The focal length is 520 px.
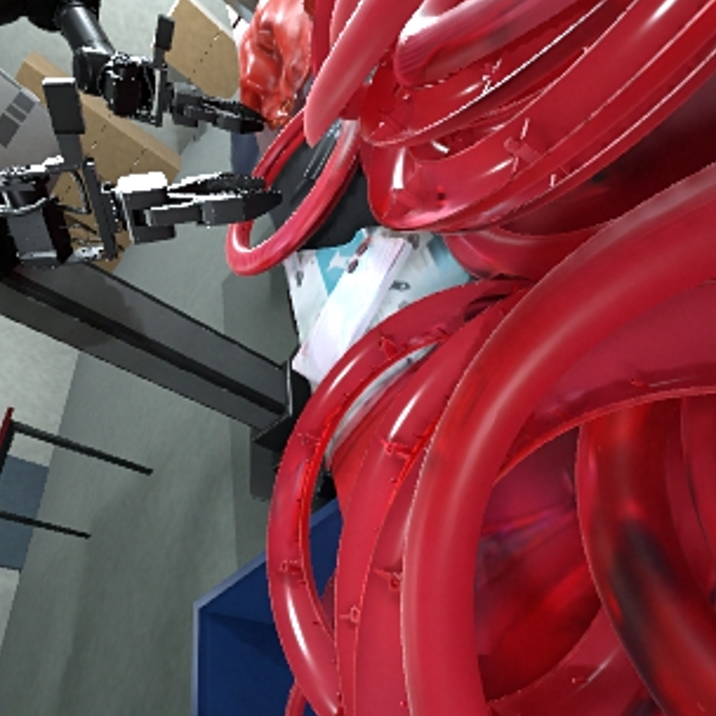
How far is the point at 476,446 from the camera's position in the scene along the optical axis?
0.228m

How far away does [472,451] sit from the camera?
22.8 centimetres

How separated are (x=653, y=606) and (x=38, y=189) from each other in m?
0.577

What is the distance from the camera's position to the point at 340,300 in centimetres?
54.2

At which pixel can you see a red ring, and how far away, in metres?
(420,321), 0.424 metres

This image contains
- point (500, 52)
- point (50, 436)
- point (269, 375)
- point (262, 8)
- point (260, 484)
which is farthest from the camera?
point (50, 436)

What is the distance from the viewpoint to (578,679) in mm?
250

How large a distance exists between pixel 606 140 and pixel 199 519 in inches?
80.52

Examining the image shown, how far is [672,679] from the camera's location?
0.213 meters

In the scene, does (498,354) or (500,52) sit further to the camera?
(500,52)

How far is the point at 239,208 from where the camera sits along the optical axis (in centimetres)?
53.0

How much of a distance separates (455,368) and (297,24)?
34.63 inches

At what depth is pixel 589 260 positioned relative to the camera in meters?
0.205

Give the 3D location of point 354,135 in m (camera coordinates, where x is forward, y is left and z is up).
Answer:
(0.641, 0.010, 0.268)

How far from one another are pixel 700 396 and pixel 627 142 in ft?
0.414

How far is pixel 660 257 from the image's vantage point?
0.187 m

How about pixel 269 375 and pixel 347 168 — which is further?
pixel 269 375

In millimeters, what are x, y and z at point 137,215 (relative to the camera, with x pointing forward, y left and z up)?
(527, 234, 149)
